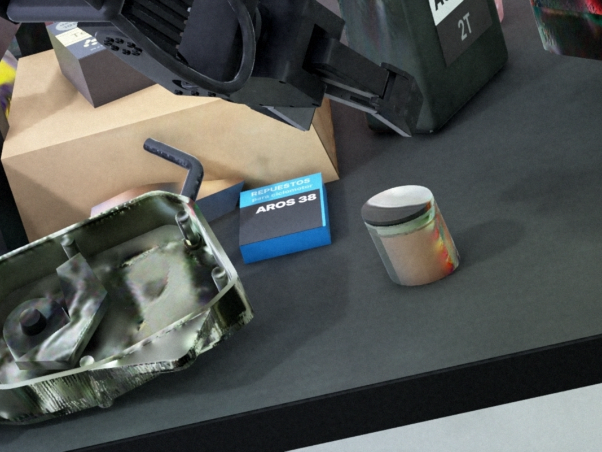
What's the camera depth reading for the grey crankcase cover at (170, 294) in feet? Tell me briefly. It's roughly 5.2 ft from the lens.
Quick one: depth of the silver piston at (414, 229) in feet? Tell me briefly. Looks like 5.2 ft.
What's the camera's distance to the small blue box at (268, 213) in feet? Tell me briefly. Approximately 5.7 ft.
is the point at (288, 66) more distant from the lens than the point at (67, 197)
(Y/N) N
